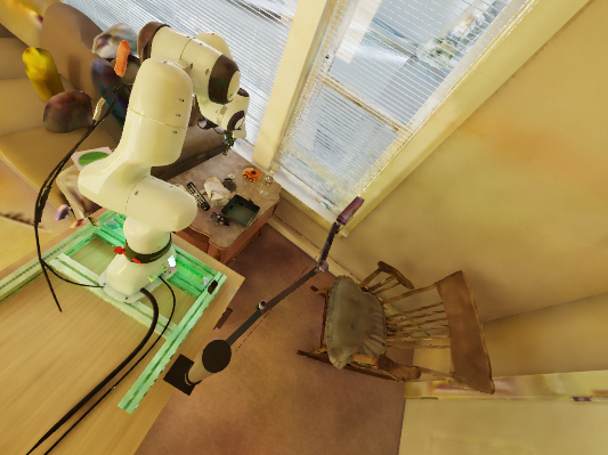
the rocking chair @ x=468, y=335 distance from lens:
115 cm
the dark green tray @ x=248, y=211 depth:
134 cm
front-most of the yellow pillow @ x=45, y=74, the spot at pixel x=188, y=341:
The spot at pixel x=188, y=341
the spot at pixel x=204, y=277 depth:
80 cm
distance the yellow pillow @ x=45, y=74 to the white cloth @ x=224, y=196:
130 cm
lens-to-white cloth @ x=224, y=196 distance:
128 cm
